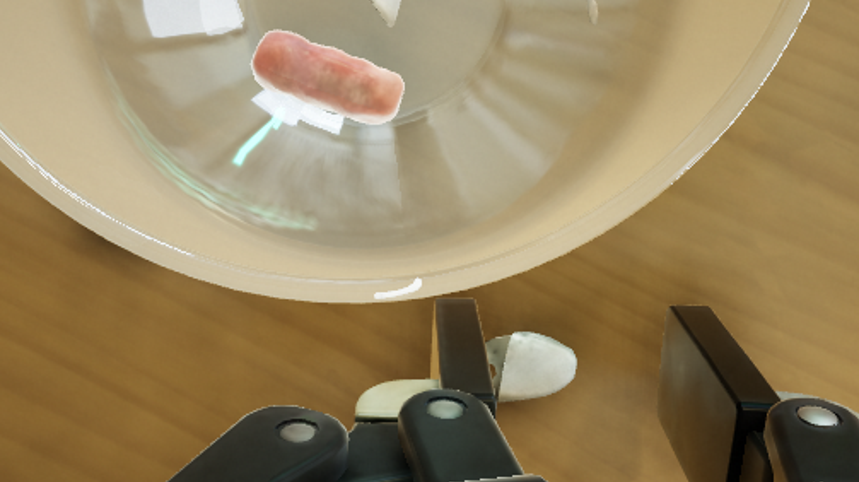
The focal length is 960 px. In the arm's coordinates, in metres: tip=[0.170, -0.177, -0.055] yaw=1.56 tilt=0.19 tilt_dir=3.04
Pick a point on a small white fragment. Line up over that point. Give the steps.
Small white fragment: at (543, 359)
Spot straight below the gripper: (554, 333)
Gap right in the image ≈ -0.003 m
Gap up in the image ≈ -0.004 m
Image right, in the arm's axes = (cos(yaw), sin(yaw)) = (cos(1.56), sin(1.56)) = (0.011, 1.000)
Image up, in the arm's axes = (-sin(yaw), cos(yaw)) = (-1.000, 0.011)
Move = gap right * image right + gap up * image up = -0.003 * (0.011, 1.000) + (-0.004) * (-1.000, 0.011) = (0.004, -0.003) m
Target = tip + move = (0.170, -0.177) + (0.004, -0.003) = (0.174, -0.180) m
Length of the move = sqrt(0.004^2 + (-0.003)^2) = 0.005 m
Lined up already (within 0.02 m)? 0.005 < 0.02, so yes
